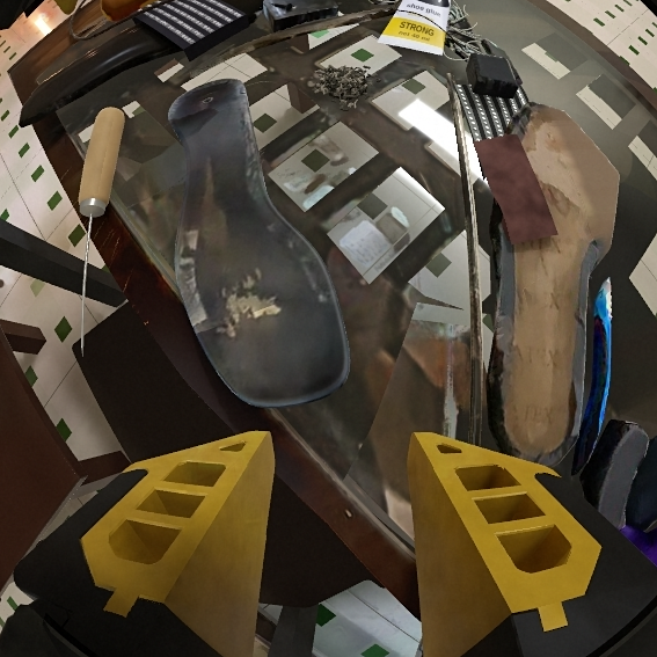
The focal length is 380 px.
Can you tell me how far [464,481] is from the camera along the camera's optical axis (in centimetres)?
7.3

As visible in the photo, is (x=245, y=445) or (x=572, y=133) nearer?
(x=245, y=445)

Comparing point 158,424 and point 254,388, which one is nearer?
point 254,388

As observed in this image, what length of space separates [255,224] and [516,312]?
14.8 centimetres

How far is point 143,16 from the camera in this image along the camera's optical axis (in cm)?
22.1

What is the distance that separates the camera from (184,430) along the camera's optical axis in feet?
1.266

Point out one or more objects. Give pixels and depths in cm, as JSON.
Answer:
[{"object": "tan insole", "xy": [540, 304], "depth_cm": 17.8}, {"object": "red brown sandpaper", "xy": [510, 175], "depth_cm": 18.8}, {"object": "long screwdriver", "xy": [465, 177], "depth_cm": 19.4}, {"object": "translucent shoe sole", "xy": [249, 261], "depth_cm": 19.7}, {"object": "black heel block", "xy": [496, 84], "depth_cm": 18.9}]

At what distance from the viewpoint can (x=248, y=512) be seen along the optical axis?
0.072m

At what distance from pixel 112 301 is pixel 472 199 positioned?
0.690m

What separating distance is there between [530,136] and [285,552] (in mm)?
441

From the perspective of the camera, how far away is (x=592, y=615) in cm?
2.8

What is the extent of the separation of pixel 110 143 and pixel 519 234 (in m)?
0.260

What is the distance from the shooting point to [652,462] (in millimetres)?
156

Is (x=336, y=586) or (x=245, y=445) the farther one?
(x=336, y=586)

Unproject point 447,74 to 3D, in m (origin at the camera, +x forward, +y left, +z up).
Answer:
(0.213, -0.082, 0.179)

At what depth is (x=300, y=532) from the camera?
0.363 meters

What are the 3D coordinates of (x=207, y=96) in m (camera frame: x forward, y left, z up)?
(0.211, 0.081, 0.156)

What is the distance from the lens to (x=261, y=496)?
0.276ft
